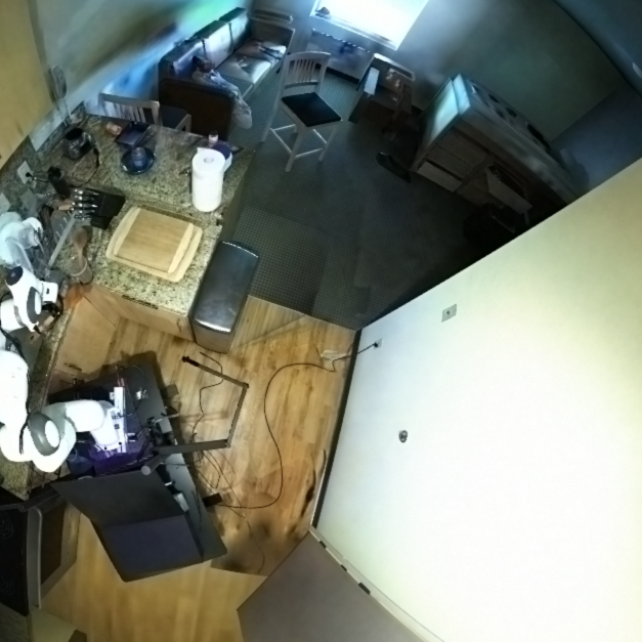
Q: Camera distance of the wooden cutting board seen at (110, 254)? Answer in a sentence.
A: The camera is 4.1 feet from the wooden cutting board seen at (110, 254).
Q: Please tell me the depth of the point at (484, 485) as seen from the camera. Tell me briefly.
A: Depth: 2.8 feet.
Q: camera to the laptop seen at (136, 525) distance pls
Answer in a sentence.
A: The laptop seen at (136, 525) sits about 3.2 feet away.
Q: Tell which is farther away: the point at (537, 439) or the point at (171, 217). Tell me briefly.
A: The point at (171, 217), by depth.
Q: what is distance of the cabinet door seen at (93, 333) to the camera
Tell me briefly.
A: Roughly 5.0 feet.
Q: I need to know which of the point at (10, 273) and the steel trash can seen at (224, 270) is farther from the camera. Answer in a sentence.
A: That would be the steel trash can seen at (224, 270).
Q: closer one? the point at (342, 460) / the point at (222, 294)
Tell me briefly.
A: Should be the point at (222, 294).
